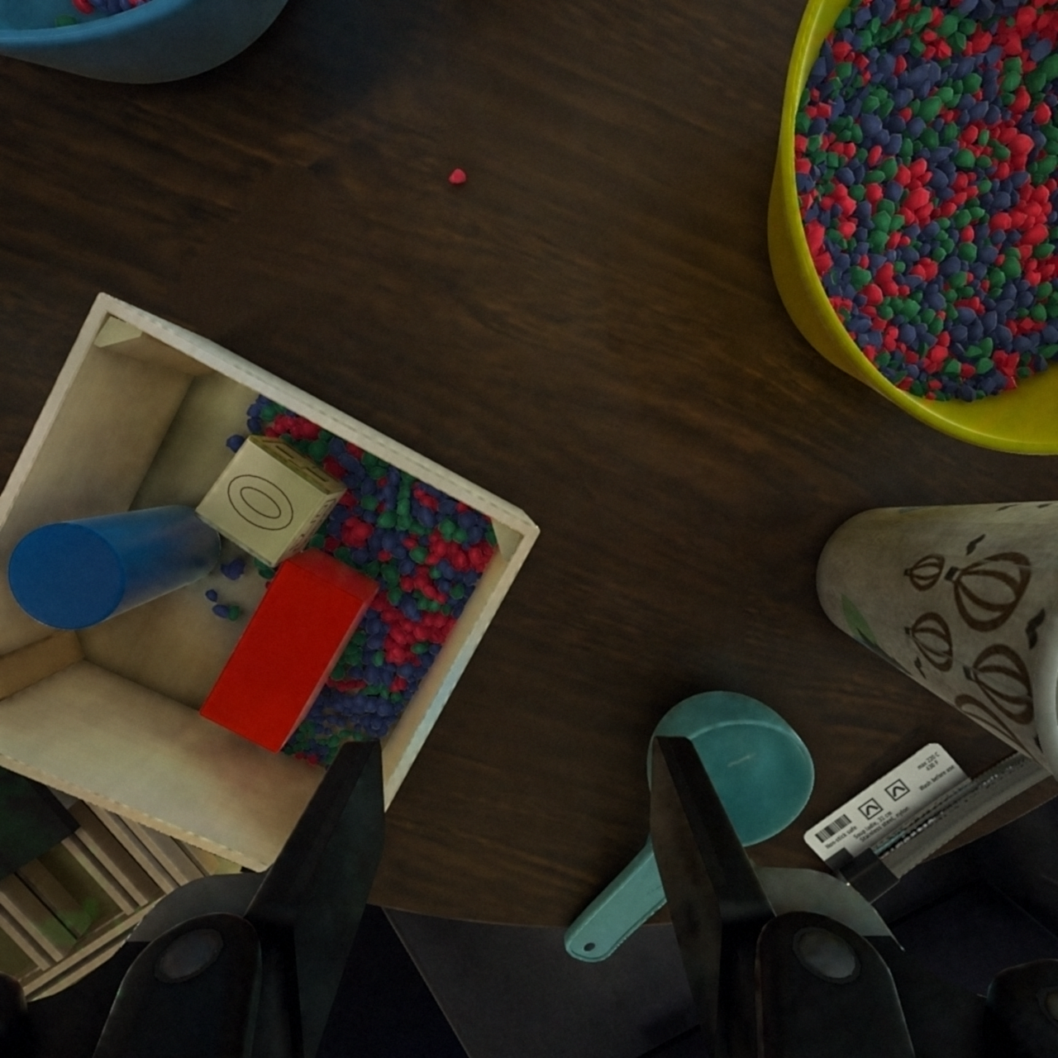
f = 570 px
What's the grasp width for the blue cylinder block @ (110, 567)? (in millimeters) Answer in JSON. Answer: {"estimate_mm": 29}
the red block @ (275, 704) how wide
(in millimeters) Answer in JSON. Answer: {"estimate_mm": 33}
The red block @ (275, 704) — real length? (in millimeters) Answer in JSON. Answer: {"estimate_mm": 64}
